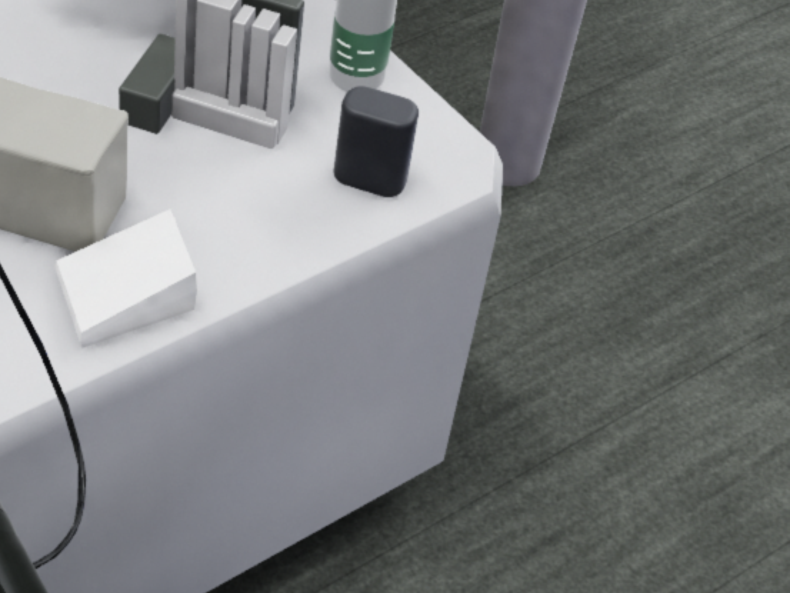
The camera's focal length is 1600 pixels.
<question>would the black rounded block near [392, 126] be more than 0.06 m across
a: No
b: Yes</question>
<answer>b</answer>
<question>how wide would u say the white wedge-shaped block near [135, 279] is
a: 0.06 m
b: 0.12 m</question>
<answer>b</answer>
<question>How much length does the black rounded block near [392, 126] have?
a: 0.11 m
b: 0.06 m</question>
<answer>a</answer>
